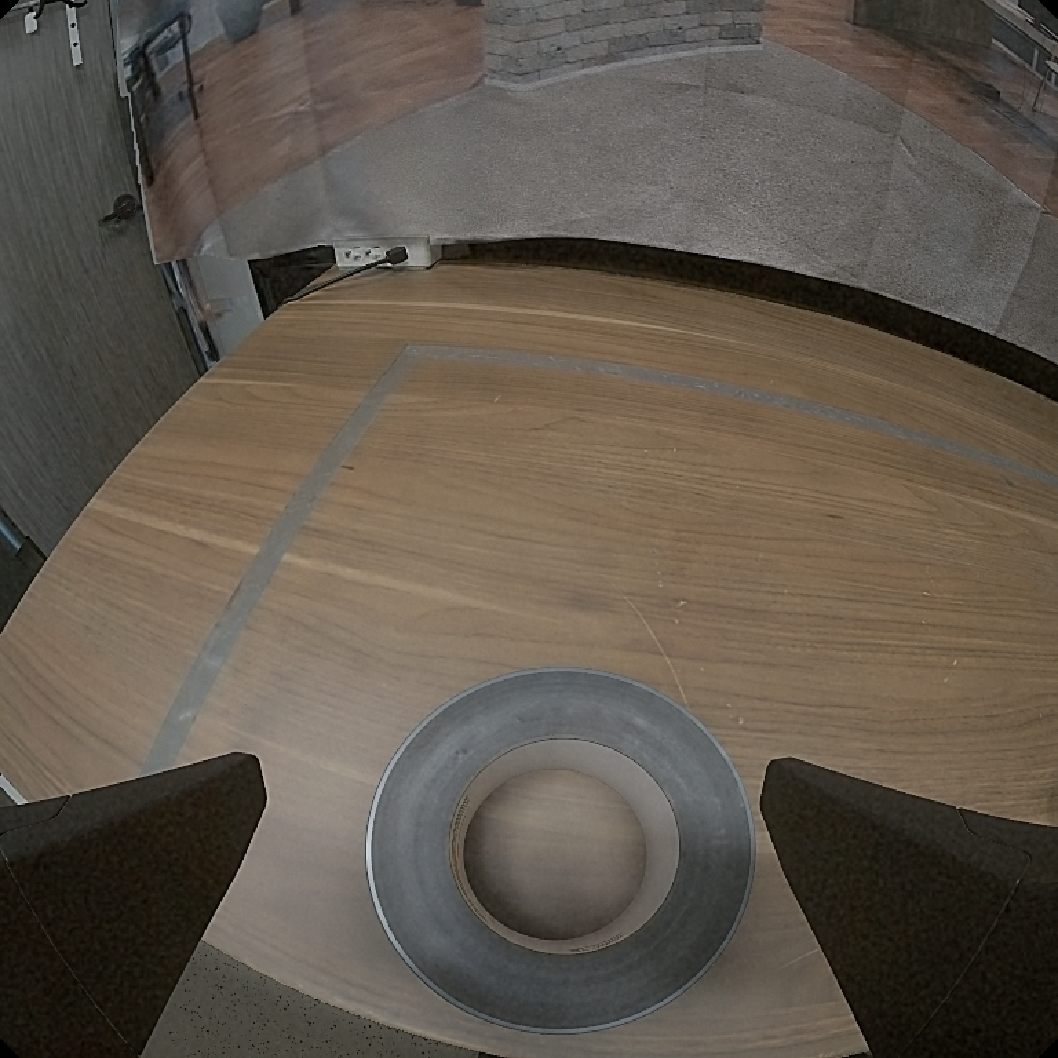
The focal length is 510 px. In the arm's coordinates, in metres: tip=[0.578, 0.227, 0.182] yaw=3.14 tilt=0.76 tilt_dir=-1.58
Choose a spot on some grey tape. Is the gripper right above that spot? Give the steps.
Grey tape: pixel (437, 896)
Where the gripper would land: (518, 853)
Gap right in the image ≈ -0.027 m
Gap up in the image ≈ -0.019 m
Image right, in the arm's axes = (cos(yaw), sin(yaw)) = (cos(3.14), sin(3.14)) = (-1.000, 0.002)
Image up, in the arm's axes = (-sin(yaw), cos(yaw)) = (-0.002, -1.000)
Move = gap right * image right + gap up * image up = -0.027 * (-1.000, 0.002) + (-0.019) * (-0.002, -1.000) = (0.027, 0.019) m
Target = tip + move = (0.578, 0.227) + (0.027, 0.019) = (0.605, 0.246) m
Length of the move = sqrt(0.027^2 + 0.019^2) = 0.033 m
Lined up (within 0.02 m)? 0.033 >= 0.02, so no
